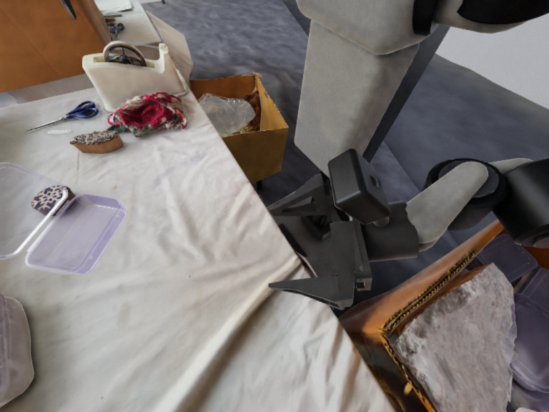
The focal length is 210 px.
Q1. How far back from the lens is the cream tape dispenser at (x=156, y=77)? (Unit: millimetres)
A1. 553

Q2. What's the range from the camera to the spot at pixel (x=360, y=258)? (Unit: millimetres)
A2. 180

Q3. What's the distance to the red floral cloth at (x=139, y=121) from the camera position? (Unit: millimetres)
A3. 516

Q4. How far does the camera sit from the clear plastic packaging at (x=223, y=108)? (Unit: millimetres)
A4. 931

